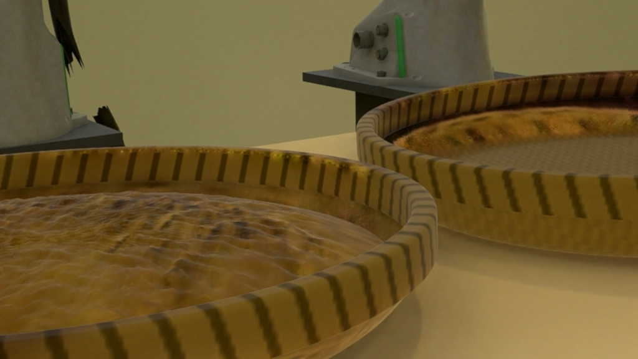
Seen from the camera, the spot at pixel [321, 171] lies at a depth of 65.7 cm.
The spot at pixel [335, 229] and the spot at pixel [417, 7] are 67.3 cm apart.
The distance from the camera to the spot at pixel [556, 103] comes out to 94.4 cm.
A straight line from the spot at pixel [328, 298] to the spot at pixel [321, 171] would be 27.2 cm long.
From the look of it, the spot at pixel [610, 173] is 78.4 cm from the camera.
